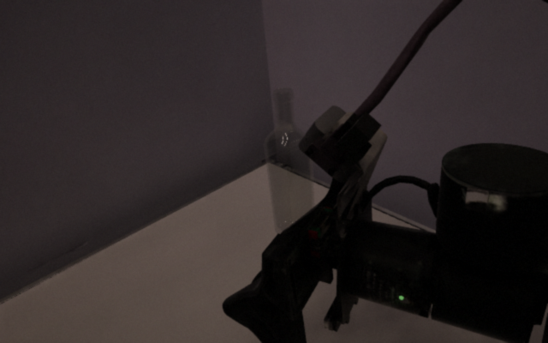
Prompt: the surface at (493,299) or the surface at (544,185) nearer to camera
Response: surface at (544,185)

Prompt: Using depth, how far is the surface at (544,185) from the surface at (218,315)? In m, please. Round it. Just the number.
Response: 0.42

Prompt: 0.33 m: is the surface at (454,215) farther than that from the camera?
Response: no

